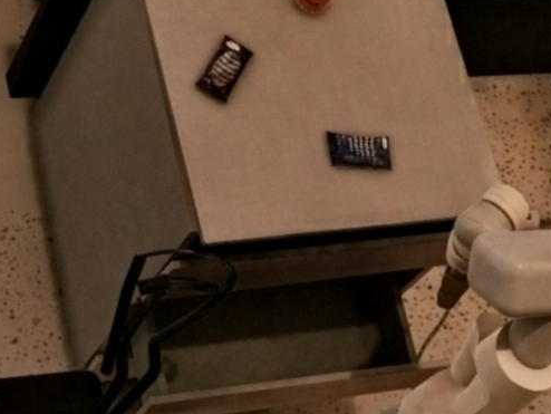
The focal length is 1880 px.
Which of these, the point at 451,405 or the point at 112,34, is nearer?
the point at 451,405

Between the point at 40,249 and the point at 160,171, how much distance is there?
0.77 m

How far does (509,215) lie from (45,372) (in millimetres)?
1277

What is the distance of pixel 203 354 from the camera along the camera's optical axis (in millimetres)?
3694

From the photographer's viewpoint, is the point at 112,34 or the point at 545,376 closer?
the point at 545,376

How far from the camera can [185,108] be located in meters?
3.30

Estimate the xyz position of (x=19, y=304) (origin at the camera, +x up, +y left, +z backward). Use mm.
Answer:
(-206, 543, -3976)

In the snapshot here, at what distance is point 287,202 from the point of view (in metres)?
3.30

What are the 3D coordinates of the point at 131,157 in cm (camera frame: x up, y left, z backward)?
(9.1, 26.9, -348.9)

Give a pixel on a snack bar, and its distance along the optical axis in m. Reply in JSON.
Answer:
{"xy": [380, 159], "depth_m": 3.385}

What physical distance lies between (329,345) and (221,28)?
0.75 meters

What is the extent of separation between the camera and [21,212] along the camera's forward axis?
4.06 metres

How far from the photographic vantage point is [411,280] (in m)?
3.77

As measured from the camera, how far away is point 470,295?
437.3 cm

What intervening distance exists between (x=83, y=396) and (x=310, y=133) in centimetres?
63.2

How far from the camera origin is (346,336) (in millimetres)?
3820

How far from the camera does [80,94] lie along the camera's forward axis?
147.47 inches
